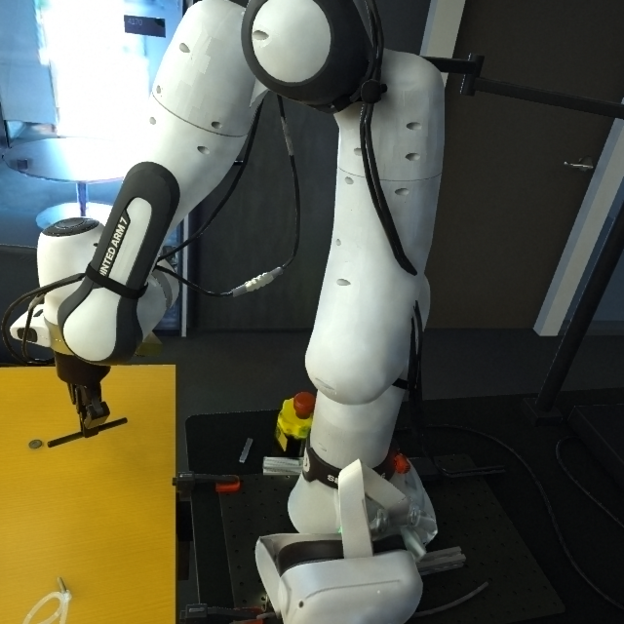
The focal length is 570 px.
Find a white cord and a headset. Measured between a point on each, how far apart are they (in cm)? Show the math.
White cord: at (65, 594), depth ≈ 73.5 cm
Headset: at (325, 569), depth ≈ 67.7 cm
Gap in the image plane ≈ 33.7 cm
Depth gap = 73.5 - 67.7 = 5.8 cm
Distance = √(gap in the image plane² + depth gap²) = √(33.7² + 5.8²) = 34.2 cm
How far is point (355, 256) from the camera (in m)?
0.601
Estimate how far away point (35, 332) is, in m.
0.780
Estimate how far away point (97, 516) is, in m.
0.853
